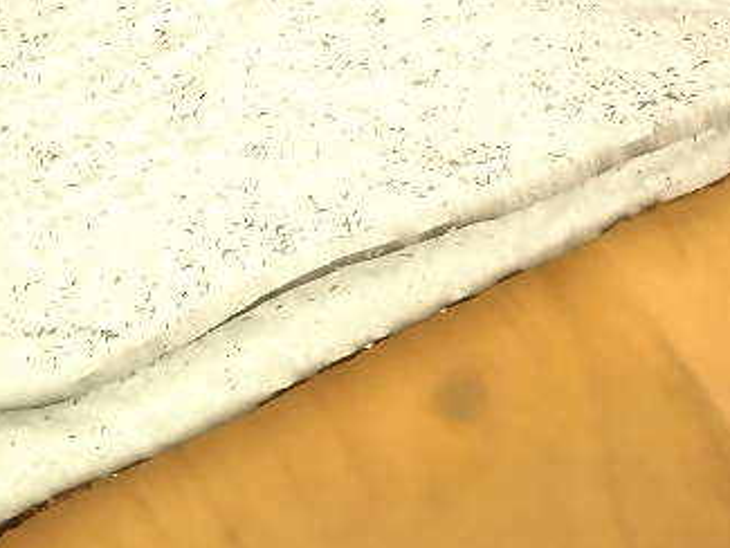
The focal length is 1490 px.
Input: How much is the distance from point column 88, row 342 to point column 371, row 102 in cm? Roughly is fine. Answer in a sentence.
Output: Measured point to point, point column 88, row 342 and point column 371, row 102 are 6 cm apart.
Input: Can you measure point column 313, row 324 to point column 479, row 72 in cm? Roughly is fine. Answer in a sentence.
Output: The direct distance between point column 313, row 324 and point column 479, row 72 works out to 5 cm.
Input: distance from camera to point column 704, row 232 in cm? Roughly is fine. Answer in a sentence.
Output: The range from the camera to point column 704, row 232 is 23 cm.
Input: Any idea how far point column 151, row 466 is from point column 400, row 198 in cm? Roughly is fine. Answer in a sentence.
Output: In the real scene, point column 151, row 466 and point column 400, row 198 are separated by 6 cm, point to point.
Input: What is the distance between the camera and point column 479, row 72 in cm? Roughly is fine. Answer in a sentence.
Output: Point column 479, row 72 sits 24 cm from the camera.
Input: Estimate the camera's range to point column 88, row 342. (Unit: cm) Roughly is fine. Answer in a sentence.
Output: The estimated depth of point column 88, row 342 from the camera is 23 cm.
